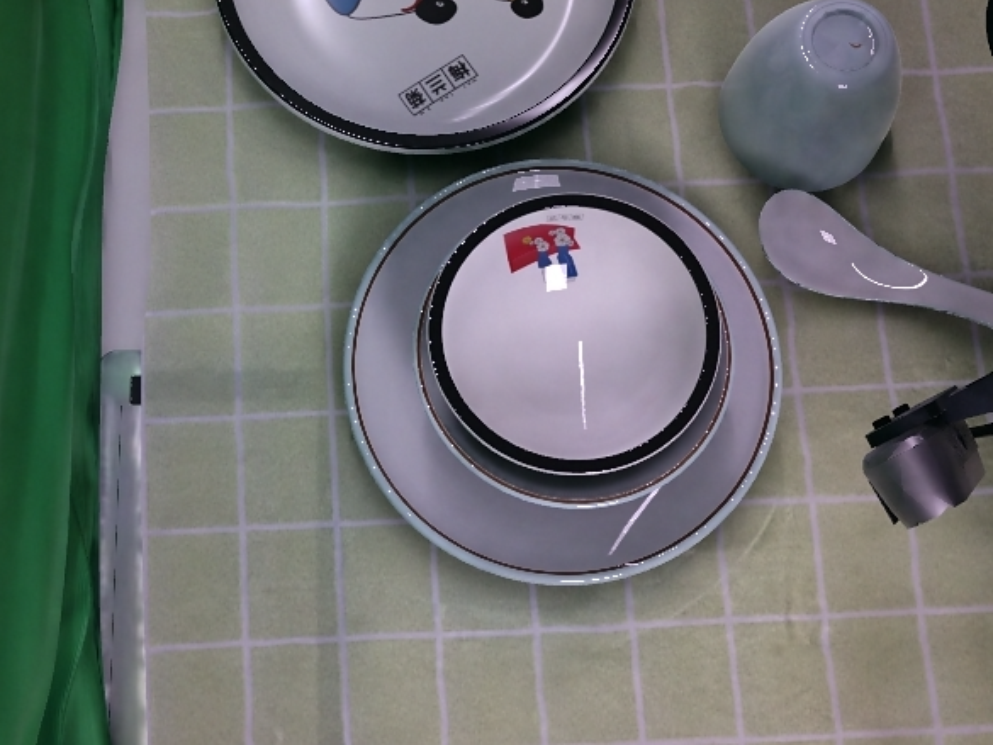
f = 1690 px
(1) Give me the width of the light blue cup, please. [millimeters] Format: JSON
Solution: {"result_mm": 68}
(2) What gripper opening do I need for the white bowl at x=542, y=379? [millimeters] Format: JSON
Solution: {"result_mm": 114}
